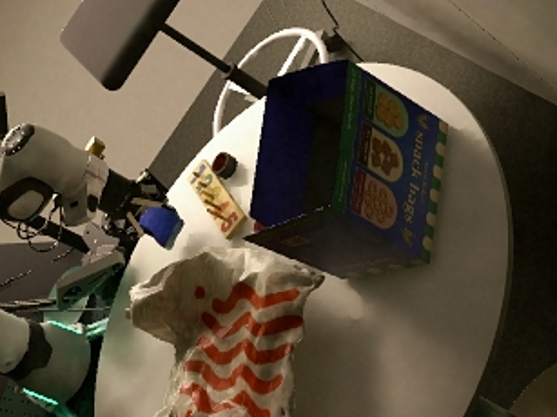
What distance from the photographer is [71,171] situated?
1.92 meters

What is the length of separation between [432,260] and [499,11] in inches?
30.48

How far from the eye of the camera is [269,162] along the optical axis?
1.69 m

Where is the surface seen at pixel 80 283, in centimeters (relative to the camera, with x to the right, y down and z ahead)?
(-38.6, 14.7, 217.9)

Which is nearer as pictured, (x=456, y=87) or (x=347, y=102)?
(x=347, y=102)

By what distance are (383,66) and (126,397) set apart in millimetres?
756

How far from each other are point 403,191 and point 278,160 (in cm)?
19.8

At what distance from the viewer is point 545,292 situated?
111.75 inches

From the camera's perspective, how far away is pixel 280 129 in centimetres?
172.8

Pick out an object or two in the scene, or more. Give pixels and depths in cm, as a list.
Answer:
- wooden number peg board (214,187): 210.1 cm
- blue sponge (164,223): 208.5 cm
- white bag (245,356): 174.6 cm

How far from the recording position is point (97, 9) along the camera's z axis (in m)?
3.27

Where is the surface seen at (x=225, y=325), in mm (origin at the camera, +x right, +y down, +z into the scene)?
(-87, 193, 1857)

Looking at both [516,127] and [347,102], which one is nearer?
[347,102]

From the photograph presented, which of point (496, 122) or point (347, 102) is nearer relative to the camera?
point (347, 102)

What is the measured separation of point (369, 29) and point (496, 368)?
137.1cm

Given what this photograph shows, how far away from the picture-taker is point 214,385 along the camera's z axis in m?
1.82

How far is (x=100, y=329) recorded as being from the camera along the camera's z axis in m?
2.26

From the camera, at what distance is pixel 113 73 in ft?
10.05
